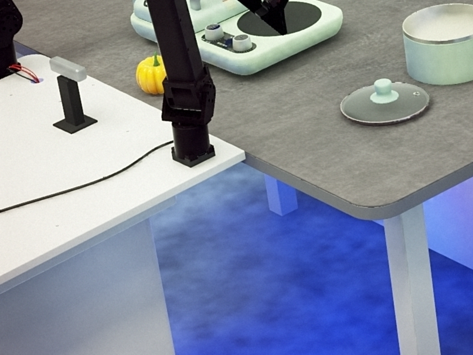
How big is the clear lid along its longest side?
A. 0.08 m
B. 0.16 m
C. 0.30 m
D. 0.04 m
B
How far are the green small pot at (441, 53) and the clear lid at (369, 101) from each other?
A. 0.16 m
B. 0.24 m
A
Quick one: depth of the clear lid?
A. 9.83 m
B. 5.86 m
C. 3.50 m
C
